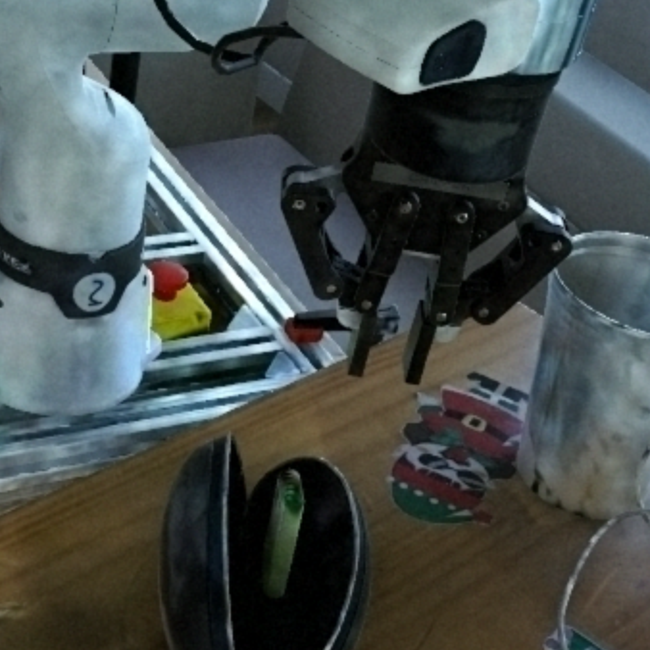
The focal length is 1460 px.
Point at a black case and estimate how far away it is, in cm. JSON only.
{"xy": [289, 637], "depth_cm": 74.1}
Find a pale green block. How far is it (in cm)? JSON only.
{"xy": [285, 520], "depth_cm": 71.7}
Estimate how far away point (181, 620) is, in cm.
68.0
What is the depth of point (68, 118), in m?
1.001
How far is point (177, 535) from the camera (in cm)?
70.3
